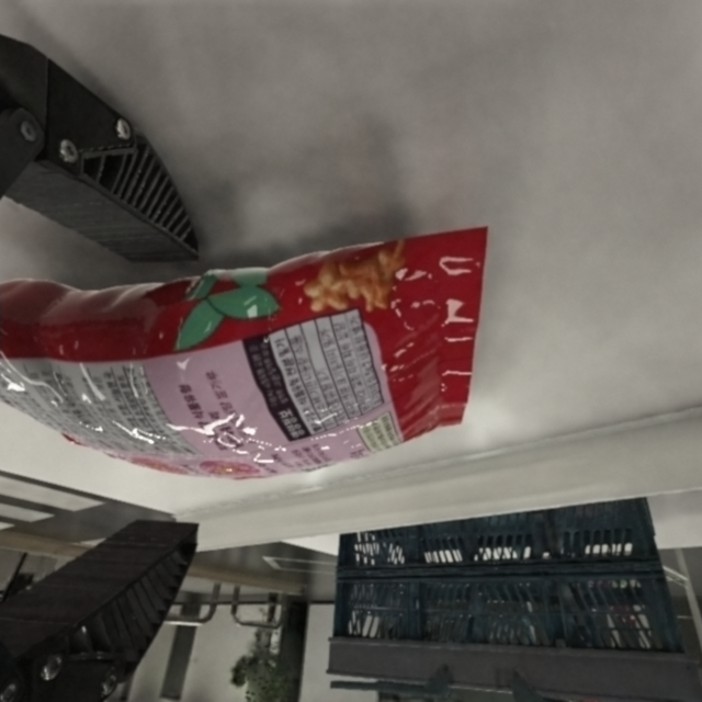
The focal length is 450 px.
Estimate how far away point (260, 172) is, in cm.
15.0
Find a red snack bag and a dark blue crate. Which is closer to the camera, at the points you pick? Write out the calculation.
Red snack bag: at (370, 351), depth ≈ 14.6 cm
Dark blue crate: at (542, 674), depth ≈ 33.4 cm
Depths: 14.6 < 33.4
Closer: red snack bag
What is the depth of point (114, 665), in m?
0.120
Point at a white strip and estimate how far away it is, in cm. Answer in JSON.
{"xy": [577, 476], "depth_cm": 30.3}
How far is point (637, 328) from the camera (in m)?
0.211
